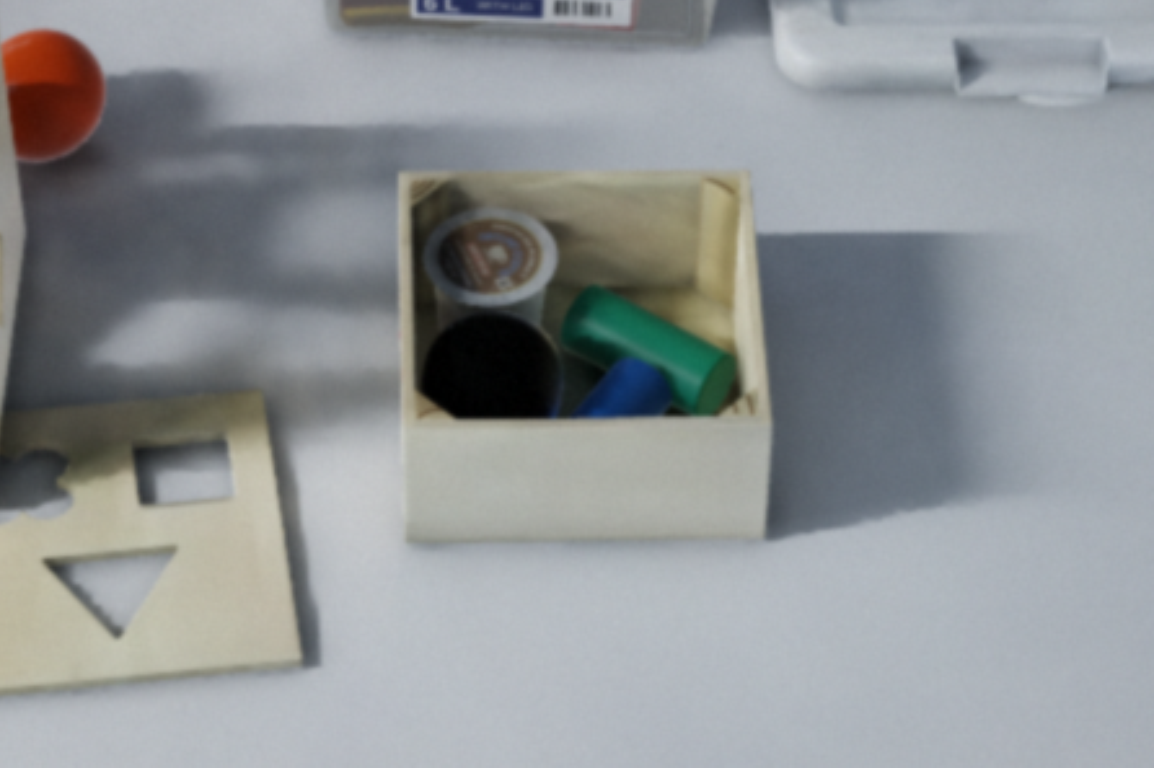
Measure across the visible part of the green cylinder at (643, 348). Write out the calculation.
Physical size: about 6.7 cm
Endpoints: (568, 310), (728, 392)
Size in pixels = sqrt((728 - 568)^2 + (392 - 310)^2) = 180 px
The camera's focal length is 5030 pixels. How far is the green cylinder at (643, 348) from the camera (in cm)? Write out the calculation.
Depth = focal length * physical size / size in pixels = 5030 * 6.7 / 180 = 187.2 cm
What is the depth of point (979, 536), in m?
1.844
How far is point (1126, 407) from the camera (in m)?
1.891
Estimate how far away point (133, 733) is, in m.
1.772
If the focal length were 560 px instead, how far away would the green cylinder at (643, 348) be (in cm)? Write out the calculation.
Depth = focal length * physical size / size in pixels = 560 * 6.7 / 180 = 20.8 cm
